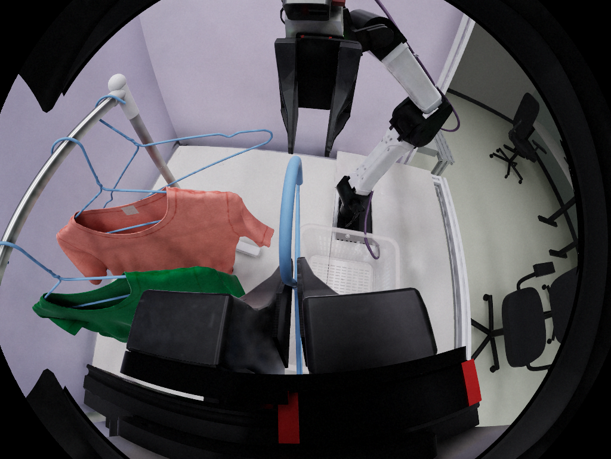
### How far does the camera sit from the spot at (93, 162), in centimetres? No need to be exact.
About 44 cm

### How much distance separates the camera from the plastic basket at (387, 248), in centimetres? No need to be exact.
About 57 cm

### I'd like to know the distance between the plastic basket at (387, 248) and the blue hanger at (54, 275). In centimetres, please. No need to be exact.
About 68 cm

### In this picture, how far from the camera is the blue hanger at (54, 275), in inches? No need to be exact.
About 6 in

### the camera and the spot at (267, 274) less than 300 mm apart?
No

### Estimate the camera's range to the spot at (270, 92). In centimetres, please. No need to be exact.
About 68 cm

